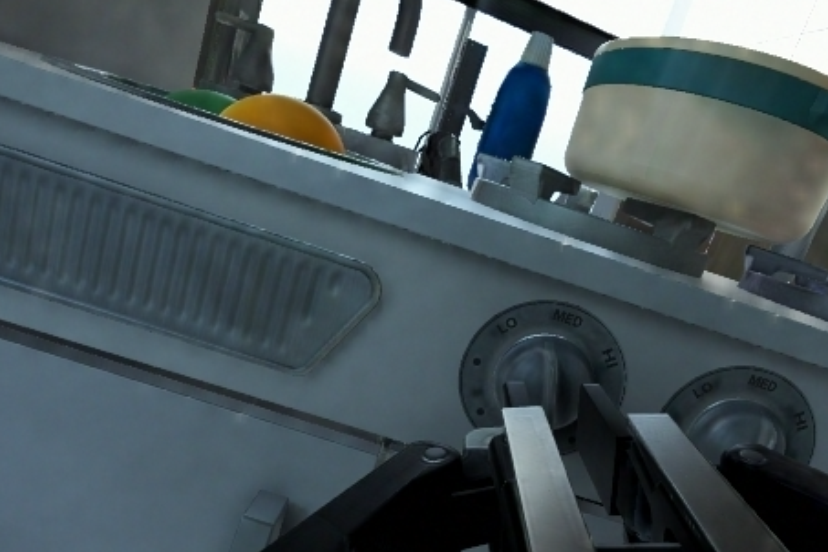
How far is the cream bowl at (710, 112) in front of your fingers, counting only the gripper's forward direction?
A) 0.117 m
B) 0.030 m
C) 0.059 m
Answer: C
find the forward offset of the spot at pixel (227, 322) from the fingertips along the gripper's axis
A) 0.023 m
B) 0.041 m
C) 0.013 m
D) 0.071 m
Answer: A
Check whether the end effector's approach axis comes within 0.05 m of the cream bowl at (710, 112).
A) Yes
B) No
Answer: B
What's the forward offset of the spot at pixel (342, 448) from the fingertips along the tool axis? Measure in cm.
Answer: 2.1 cm
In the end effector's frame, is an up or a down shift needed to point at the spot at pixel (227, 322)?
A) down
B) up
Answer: B
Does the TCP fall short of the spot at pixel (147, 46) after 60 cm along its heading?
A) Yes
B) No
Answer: B
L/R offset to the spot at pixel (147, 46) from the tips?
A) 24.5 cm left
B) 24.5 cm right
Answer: A
